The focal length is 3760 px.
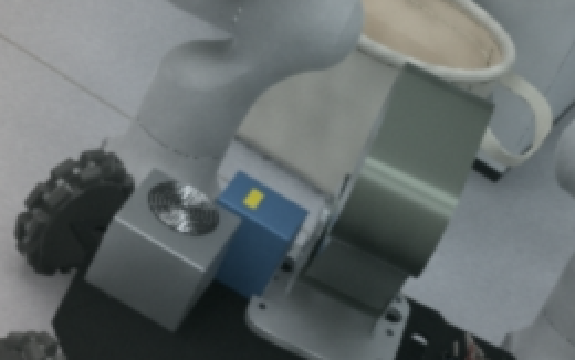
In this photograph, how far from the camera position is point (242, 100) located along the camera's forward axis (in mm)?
4072

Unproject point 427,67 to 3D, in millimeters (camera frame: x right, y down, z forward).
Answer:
(162, -130, 4336)

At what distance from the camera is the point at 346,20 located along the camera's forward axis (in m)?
4.009

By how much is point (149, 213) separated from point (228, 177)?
539 mm

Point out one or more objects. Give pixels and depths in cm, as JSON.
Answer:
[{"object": "robot cart", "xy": [304, 327], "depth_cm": 395.4}]

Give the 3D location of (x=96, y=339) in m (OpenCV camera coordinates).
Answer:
(-0.193, 0.161, 3.797)

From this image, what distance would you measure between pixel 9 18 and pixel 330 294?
718 millimetres

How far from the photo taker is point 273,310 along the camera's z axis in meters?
3.957

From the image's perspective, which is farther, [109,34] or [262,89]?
[109,34]

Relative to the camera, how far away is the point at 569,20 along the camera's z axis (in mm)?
4522

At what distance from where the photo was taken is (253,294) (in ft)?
13.012

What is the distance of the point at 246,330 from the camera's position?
12.874 feet

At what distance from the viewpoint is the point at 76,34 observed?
452.1cm

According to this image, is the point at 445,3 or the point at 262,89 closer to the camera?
the point at 262,89

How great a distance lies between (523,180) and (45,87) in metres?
0.656

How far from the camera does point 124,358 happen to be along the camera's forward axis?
149.21 inches

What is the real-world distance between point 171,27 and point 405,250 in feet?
3.182

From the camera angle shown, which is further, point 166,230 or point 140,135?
point 140,135
